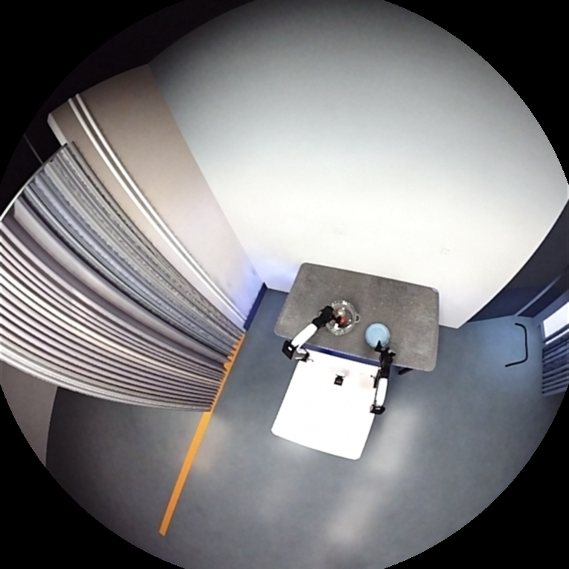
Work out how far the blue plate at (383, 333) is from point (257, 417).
Approximately 1.64 m.
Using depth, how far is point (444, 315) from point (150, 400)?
Approximately 3.04 m.
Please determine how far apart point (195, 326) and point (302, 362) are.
Approximately 1.01 m.
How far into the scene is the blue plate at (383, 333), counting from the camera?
Approximately 1.49 m.
